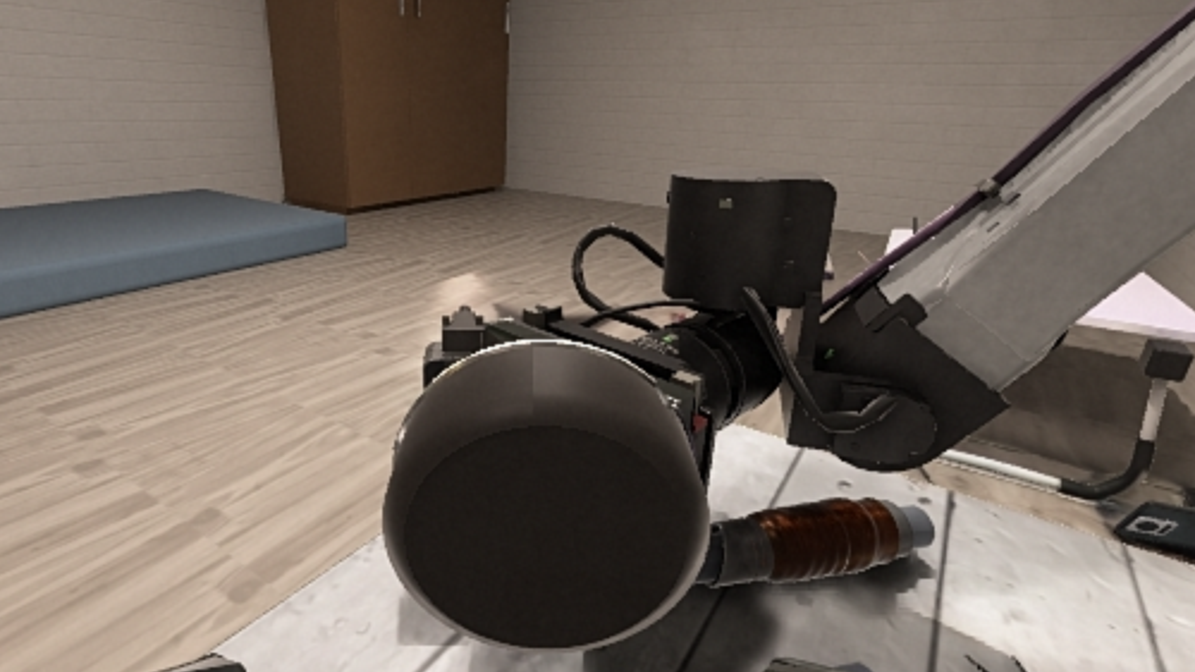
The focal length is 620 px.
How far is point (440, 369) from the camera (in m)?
0.31
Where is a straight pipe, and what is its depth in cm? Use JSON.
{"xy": [852, 532], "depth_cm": 33.0}
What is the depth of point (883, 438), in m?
0.26
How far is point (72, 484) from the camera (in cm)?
89.7
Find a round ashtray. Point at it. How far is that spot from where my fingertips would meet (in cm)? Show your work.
Where the fingertips would meet: pixel (496, 652), depth ≈ 10.2 cm
Round ashtray: pixel (481, 501), depth ≈ 14.8 cm
Ahead = object depth − fingertip depth = 14.8 − 10.2 = 4.6 cm
Right of the fingertips ≈ -0.4 cm
Down from the fingertips ≈ -1.3 cm
Total distance = √(ahead² + right² + down²) = √(4.6² + (-0.4)² + (-1.3)²) = 4.8 cm
